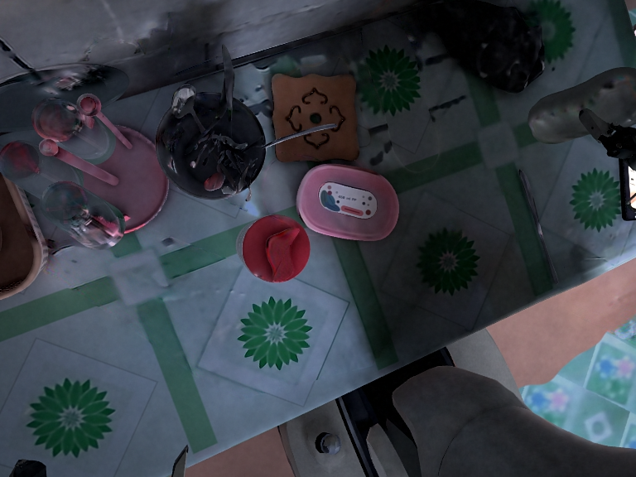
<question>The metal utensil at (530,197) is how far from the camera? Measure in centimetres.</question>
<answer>83.4</answer>
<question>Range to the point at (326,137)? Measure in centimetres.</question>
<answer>75.4</answer>
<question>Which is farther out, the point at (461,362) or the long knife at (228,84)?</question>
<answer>point at (461,362)</answer>
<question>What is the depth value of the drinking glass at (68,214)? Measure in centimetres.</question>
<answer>52.7</answer>
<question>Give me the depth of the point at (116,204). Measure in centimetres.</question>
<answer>69.4</answer>
